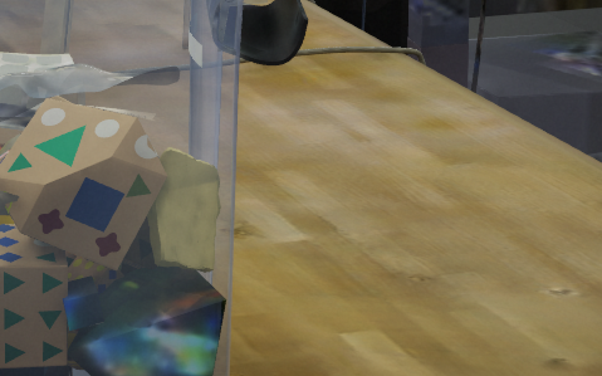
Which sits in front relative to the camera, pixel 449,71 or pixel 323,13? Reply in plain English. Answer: Of pixel 449,71 and pixel 323,13, the one in front from the camera's view is pixel 323,13.
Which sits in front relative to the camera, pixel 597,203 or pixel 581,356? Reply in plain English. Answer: Of pixel 597,203 and pixel 581,356, the one in front from the camera's view is pixel 581,356.
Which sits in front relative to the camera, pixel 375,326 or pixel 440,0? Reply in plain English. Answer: Of pixel 375,326 and pixel 440,0, the one in front from the camera's view is pixel 375,326.
